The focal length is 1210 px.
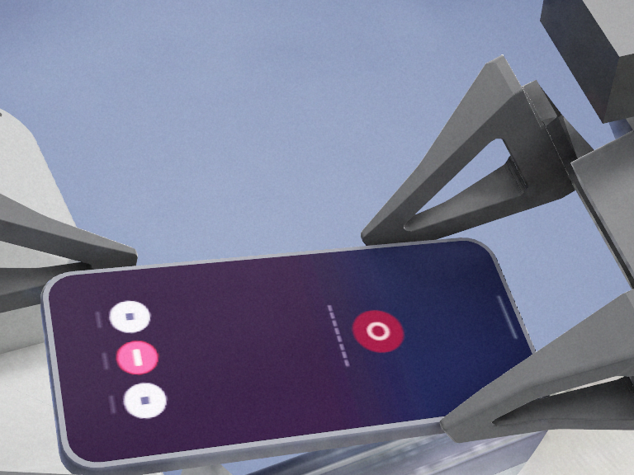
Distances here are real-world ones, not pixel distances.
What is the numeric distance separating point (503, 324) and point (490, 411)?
4.9 cm

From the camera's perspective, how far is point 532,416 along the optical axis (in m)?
0.384

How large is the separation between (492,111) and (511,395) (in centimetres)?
9.5

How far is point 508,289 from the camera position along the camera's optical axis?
16.73 inches

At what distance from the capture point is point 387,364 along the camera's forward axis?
395mm

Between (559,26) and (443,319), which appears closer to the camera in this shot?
(559,26)

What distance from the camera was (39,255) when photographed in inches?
43.47

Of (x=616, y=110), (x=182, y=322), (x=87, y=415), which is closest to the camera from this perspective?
(x=616, y=110)

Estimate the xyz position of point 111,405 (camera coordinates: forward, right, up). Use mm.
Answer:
(369, -62, -51)

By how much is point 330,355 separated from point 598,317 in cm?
9.0

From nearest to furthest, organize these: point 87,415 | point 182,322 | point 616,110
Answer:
point 616,110, point 87,415, point 182,322

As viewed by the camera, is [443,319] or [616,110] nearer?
[616,110]

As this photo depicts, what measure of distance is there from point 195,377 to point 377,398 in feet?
0.191

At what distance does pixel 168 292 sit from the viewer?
1.312ft

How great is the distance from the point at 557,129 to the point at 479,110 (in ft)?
0.104

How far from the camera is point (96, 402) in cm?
36.9

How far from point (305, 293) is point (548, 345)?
0.290 ft

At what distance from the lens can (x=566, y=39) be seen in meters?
0.327

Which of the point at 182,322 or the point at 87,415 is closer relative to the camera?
the point at 87,415

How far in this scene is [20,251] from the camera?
3.588ft

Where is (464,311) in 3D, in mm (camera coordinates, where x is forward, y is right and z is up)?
(415, 50, -25)

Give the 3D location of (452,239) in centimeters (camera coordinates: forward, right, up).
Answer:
(43.6, 4.9, -0.1)

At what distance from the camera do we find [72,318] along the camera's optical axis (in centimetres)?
38.7
